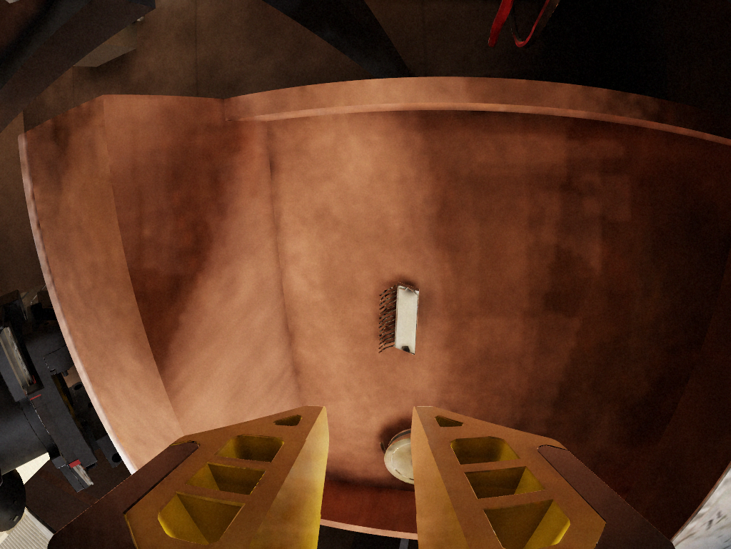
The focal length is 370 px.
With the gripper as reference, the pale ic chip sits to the right.
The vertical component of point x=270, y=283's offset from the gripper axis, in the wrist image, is 0.2 in up.
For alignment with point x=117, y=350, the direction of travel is left.
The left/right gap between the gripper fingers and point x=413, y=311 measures 0.7 in to the right.
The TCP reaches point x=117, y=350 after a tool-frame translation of 3.0 in to the left, 0.5 in up and 0.2 in forward.
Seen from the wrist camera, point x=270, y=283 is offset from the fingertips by 1.8 in to the left.
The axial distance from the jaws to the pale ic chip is 2.8 in.
